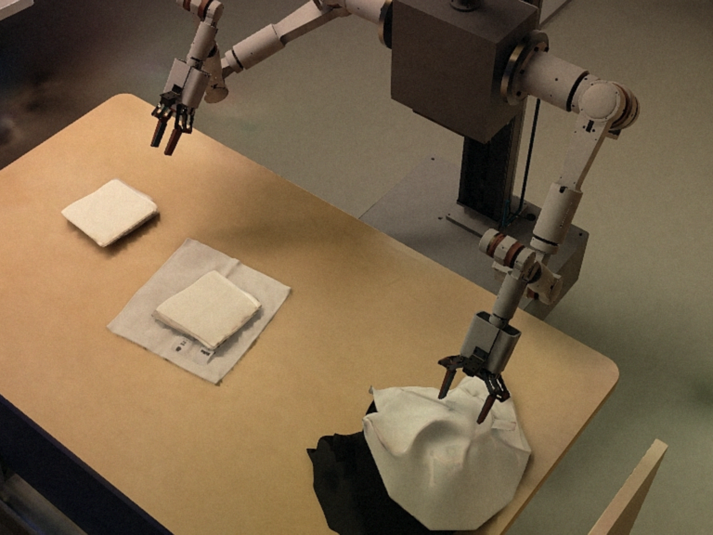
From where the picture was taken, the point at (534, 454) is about 1.88 metres away.
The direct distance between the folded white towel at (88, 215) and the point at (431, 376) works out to 0.90 metres.
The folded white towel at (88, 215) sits 2.27 metres from the camera.
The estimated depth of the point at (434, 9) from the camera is 2.07 metres.
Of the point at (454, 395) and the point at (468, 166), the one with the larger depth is the point at (468, 166).
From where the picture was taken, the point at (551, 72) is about 2.01 metres away.
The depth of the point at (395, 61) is 2.22 metres.
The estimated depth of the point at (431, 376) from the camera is 2.00 metres.
